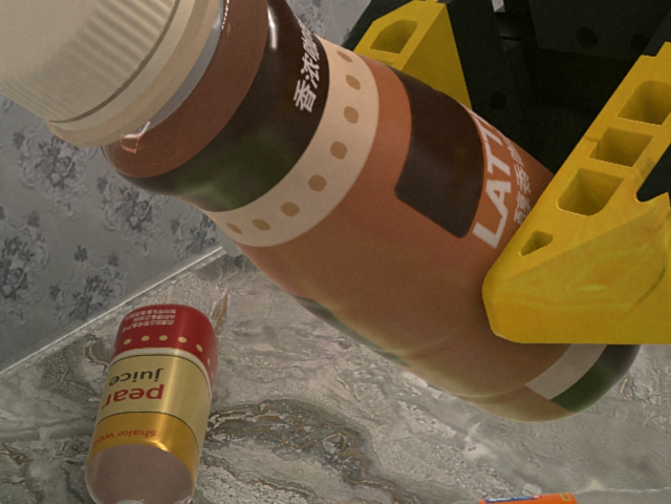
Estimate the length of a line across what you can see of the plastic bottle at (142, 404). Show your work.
Real span ≈ 6.6 cm
Edges: (101, 396), (208, 417)
Span in the image = sqrt((208 - 101)^2 + (417 - 396)^2) = 109 px
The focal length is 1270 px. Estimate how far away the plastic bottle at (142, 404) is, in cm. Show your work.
Distance = focal length * real span / span in the image = 1270 * 6.6 / 109 = 76.9 cm
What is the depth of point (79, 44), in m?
0.192
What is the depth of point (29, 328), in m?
0.956
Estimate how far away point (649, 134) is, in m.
0.250
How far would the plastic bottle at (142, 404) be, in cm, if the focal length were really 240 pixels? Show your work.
Distance = focal length * real span / span in the image = 240 * 6.6 / 109 = 14.5 cm
